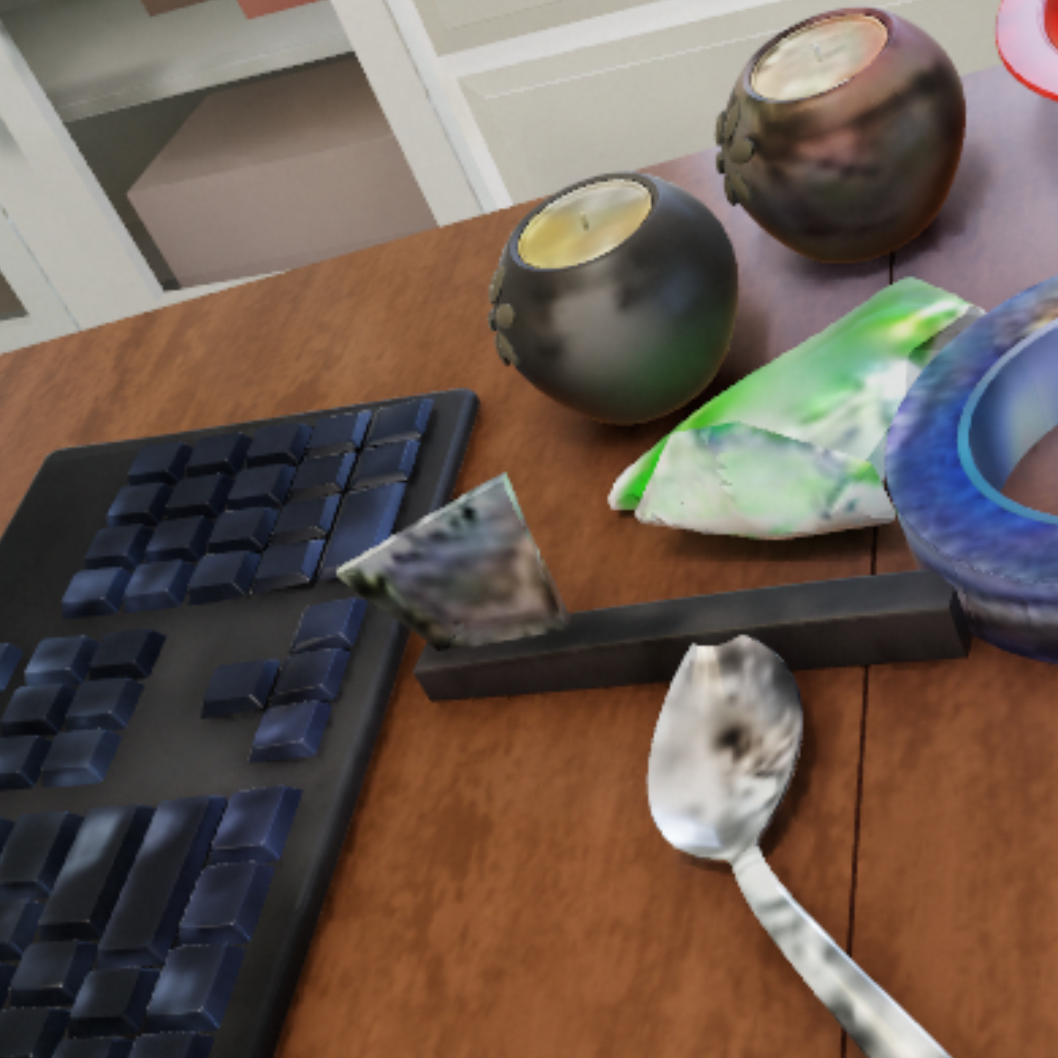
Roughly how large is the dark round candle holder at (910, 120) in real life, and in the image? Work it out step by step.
Physical span: about 6.3 cm
Edge pixels: (780, 240), (912, 21)
Span in the image = sqrt((912 - 780)^2 + (240 - 21)^2) = 256 px
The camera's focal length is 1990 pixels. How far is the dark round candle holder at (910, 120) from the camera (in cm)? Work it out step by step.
Distance from the camera = focal length * physical span / span in the image = 1990 * 6.3 / 256 = 49.0 cm
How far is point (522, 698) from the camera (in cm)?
47.1
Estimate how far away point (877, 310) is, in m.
0.494
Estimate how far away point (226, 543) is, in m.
0.543
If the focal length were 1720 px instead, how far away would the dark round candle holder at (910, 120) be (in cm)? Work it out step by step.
Distance from the camera = focal length * physical span / span in the image = 1720 * 6.3 / 256 = 42.3 cm
